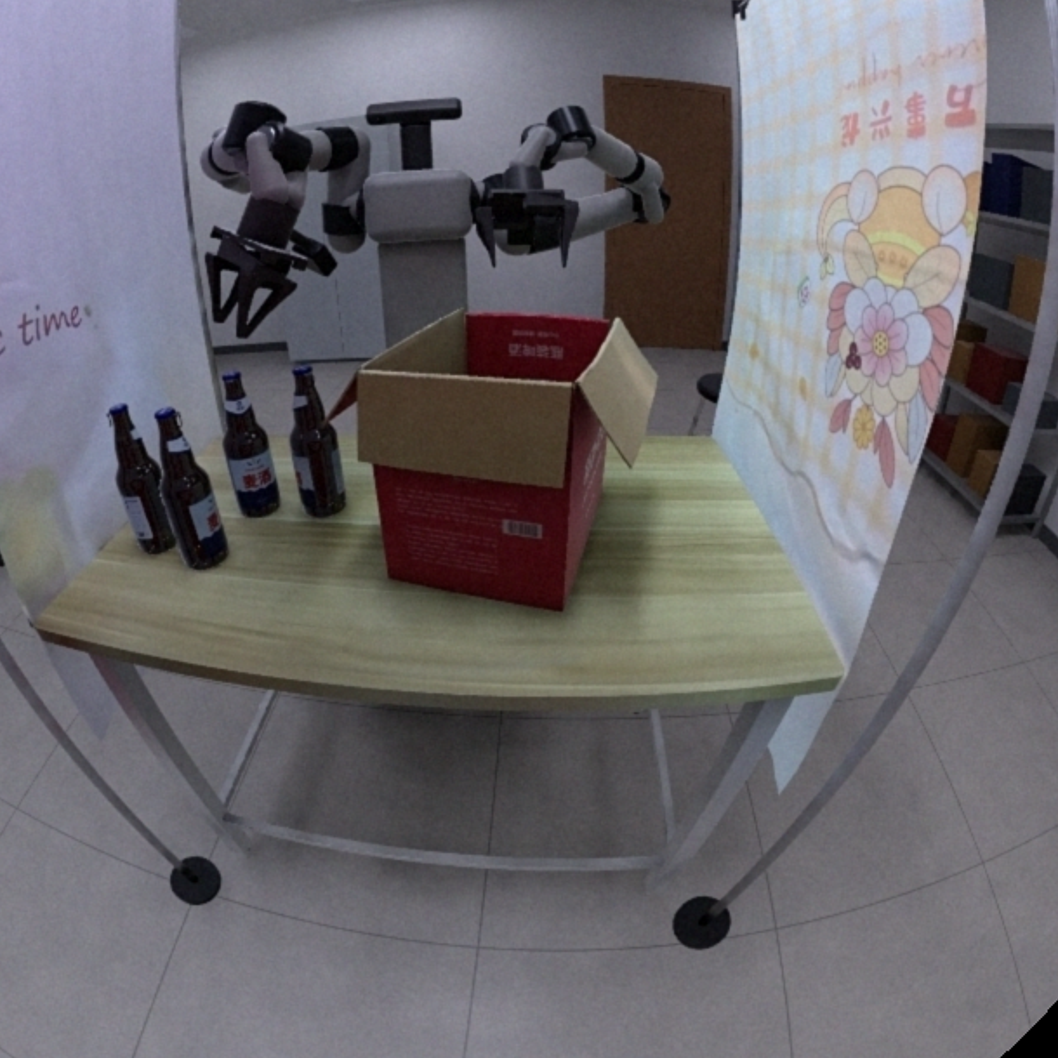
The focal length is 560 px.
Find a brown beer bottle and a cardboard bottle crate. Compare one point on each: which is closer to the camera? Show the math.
Brown beer bottle: pixel (308, 436), depth ≈ 74.4 cm
Cardboard bottle crate: pixel (495, 532), depth ≈ 58.0 cm
Compare the depths: 58.0 < 74.4
Answer: cardboard bottle crate
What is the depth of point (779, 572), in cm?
62.6
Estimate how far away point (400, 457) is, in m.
0.54
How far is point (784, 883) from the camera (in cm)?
78.2
